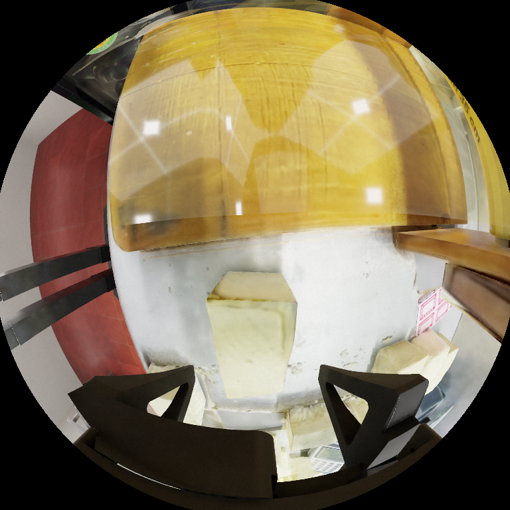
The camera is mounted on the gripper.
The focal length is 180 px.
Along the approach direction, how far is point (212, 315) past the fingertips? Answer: 0.015 meters
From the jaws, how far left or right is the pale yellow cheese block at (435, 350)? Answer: Right 0.275 meters
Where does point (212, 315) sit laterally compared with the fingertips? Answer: Left 0.032 meters
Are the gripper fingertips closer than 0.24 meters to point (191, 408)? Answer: Yes
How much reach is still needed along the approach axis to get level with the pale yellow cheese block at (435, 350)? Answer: 0.044 meters
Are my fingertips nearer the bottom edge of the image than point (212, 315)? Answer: Yes
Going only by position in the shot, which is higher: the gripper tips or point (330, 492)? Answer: The gripper tips
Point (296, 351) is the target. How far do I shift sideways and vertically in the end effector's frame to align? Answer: Right 0.048 meters, down 0.029 meters
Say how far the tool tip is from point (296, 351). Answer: 0.105 meters
